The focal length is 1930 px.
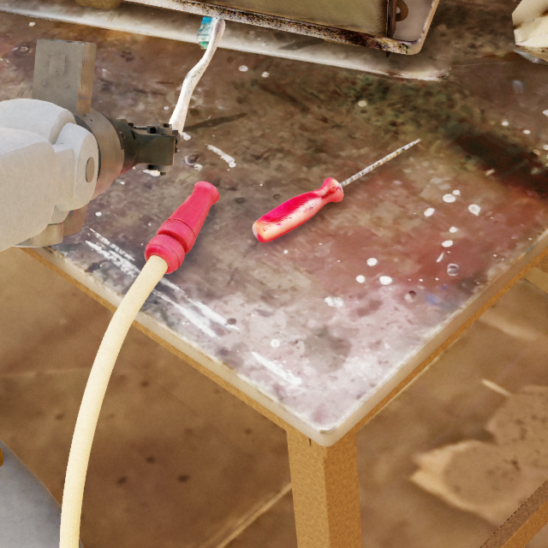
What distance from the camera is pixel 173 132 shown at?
5.316 feet

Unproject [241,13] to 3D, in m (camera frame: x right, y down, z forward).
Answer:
(-0.032, -0.249, 1.847)

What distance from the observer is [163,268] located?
166.9 centimetres

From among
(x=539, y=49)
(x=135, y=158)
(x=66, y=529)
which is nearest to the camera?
(x=135, y=158)

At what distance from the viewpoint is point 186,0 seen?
6.092ft

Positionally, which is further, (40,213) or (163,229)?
(163,229)

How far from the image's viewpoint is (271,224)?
1.693 m

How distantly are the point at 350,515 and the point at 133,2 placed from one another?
542 millimetres

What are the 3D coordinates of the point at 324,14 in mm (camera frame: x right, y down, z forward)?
(48, -246, 1828)

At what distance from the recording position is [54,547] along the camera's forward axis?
2086 millimetres

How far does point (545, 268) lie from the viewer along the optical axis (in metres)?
2.409

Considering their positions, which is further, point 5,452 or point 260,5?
point 5,452

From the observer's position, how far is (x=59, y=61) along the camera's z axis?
1.453 meters

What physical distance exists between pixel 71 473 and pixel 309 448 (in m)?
0.216

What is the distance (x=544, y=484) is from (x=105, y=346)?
70.3 centimetres

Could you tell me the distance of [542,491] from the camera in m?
2.137
